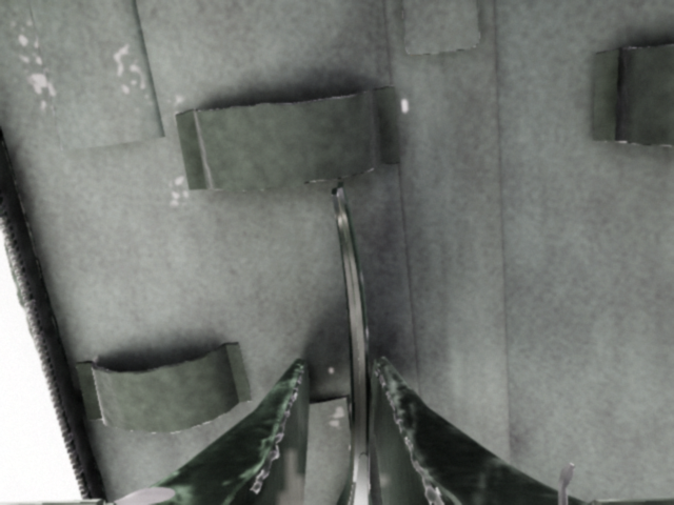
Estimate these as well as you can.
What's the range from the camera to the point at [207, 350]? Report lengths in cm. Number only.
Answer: 14.6
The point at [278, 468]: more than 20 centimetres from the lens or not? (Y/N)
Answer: N.
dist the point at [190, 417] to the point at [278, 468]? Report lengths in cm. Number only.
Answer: 5.4
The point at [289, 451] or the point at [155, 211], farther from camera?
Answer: point at [155, 211]
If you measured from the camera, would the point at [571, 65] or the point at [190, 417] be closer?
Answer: point at [571, 65]
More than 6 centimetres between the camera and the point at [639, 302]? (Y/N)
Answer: Y.
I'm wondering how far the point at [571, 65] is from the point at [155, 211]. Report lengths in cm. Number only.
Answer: 9.3
